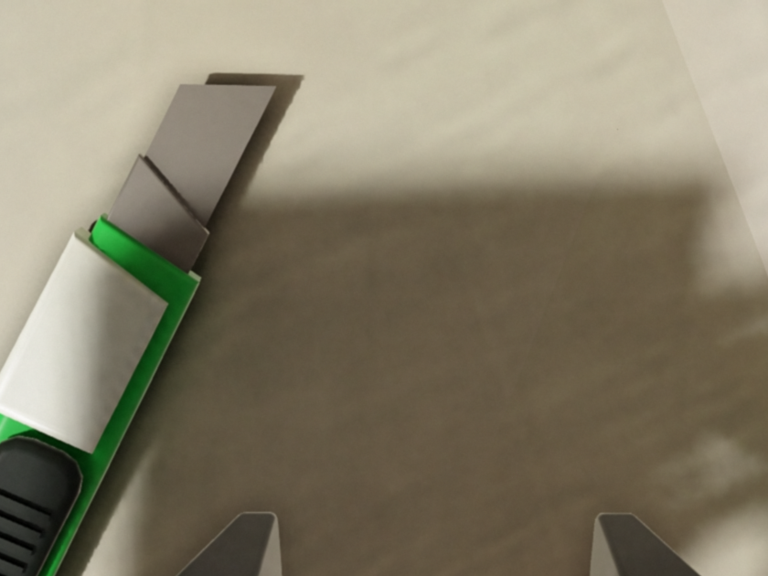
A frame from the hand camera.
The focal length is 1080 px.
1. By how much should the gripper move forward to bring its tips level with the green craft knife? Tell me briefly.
Roughly 1.5 cm.
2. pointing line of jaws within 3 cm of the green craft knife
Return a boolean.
False
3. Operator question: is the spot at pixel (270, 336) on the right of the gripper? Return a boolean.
False
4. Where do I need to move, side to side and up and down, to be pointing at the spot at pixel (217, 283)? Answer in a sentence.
Adjust 2.9 cm left and 1.9 cm up.
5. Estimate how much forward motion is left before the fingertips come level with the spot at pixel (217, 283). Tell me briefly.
About 3.3 cm along the axis.
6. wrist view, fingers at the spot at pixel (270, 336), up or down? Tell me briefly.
Up, in the camera frame.
